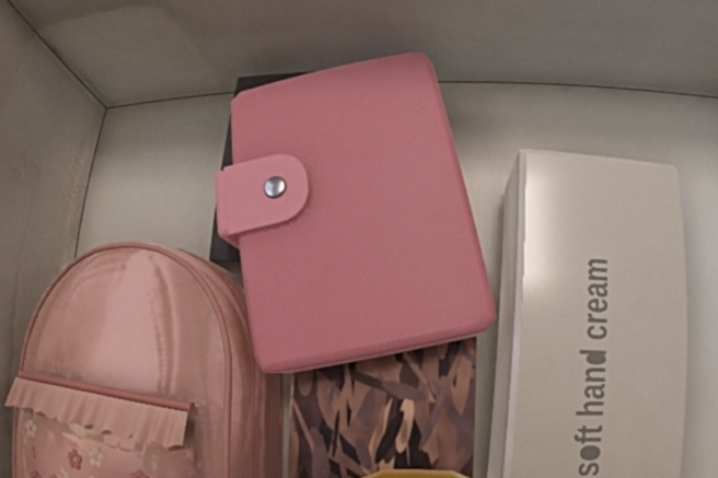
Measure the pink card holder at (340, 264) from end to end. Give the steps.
True size ≈ 7.2 cm
Endpoints: (230, 243), (466, 187)
Size in pixels = √((466 - 230)² + (243 - 187)²) = 243 px
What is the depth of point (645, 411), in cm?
12.4
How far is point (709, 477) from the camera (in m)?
0.14
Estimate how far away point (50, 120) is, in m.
0.15
